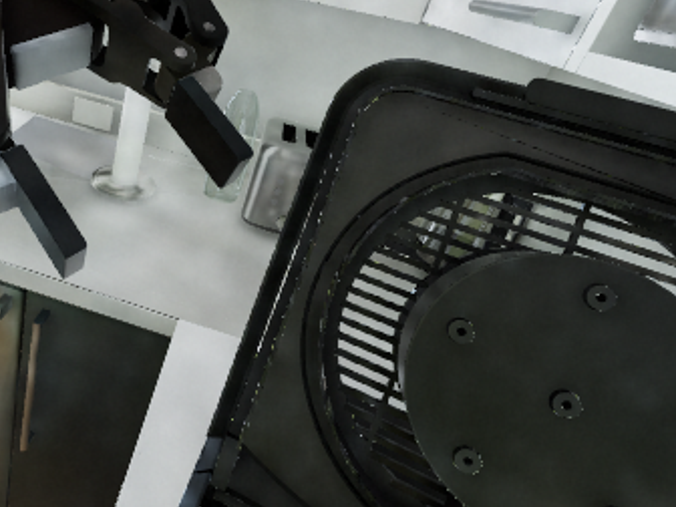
| the point at (x=668, y=479) distance from viewpoint | 16.4 centimeters |
| depth to the point at (x=220, y=208) | 106.9 centimeters |
| camera depth of the point at (x=471, y=125) | 17.4 centimeters |
| the point at (x=489, y=493) depth estimate | 16.3 centimeters |
| measured depth of the point at (x=216, y=163) | 15.4 centimeters |
